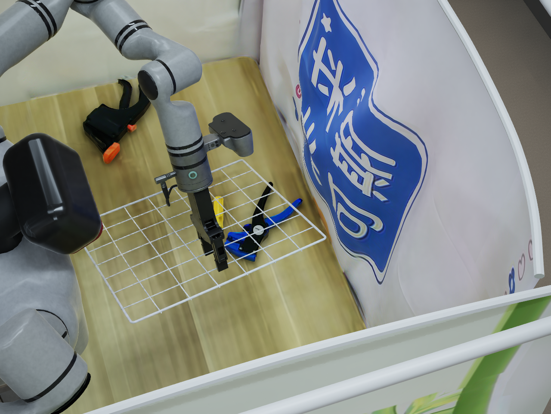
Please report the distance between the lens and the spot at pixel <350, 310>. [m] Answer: around 1.74 m
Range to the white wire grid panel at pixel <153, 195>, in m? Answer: around 1.77 m
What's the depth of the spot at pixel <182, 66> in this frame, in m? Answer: around 1.37 m
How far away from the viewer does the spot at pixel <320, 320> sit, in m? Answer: around 1.73 m
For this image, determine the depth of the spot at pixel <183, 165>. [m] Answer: around 1.44 m
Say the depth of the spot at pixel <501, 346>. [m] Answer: around 0.83 m
